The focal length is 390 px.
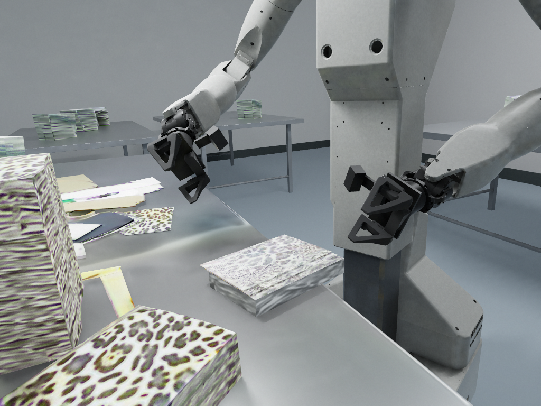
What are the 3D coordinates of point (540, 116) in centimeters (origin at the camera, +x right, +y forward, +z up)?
(50.5, 73.2, 16.2)

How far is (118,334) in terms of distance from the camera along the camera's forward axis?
17.00 inches

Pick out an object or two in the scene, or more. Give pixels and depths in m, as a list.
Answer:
- flat leopard sheet [162,217]: 1.016 m

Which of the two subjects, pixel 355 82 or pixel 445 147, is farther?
pixel 355 82

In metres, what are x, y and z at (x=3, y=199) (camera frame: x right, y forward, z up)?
(-0.282, 0.412, 0.004)

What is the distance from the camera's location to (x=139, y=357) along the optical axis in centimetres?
39.4

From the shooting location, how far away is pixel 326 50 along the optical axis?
92.1cm

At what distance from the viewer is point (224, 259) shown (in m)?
0.68

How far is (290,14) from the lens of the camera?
3.605 feet

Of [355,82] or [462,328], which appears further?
[462,328]

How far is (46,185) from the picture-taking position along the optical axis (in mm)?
468

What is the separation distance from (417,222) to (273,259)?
2.268 feet

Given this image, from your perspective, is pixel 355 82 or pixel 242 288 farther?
pixel 355 82

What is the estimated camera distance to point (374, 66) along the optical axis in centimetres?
81.9

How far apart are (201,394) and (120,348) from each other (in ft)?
0.33

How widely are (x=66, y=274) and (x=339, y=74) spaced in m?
0.68

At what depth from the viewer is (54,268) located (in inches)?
18.07

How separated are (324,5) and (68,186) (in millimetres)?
1049
